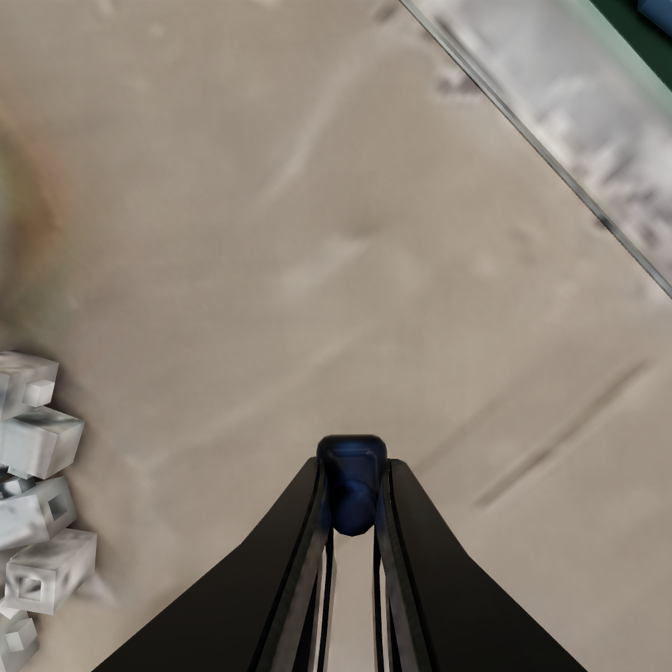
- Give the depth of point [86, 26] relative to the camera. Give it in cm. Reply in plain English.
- Point [86, 26] has a depth from the camera of 16.0 centimeters.
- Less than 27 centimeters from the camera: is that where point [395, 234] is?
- Yes.
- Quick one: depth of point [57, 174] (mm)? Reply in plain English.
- Point [57, 174] appears at a camera distance of 165 millimeters.
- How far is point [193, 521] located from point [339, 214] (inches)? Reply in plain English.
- A straight line from point [193, 521] to point [339, 214] would be 4.9 inches long.
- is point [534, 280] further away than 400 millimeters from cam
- No.
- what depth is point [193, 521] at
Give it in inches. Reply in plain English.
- Relative to the camera, point [193, 521] sits at a depth of 6.9 inches.
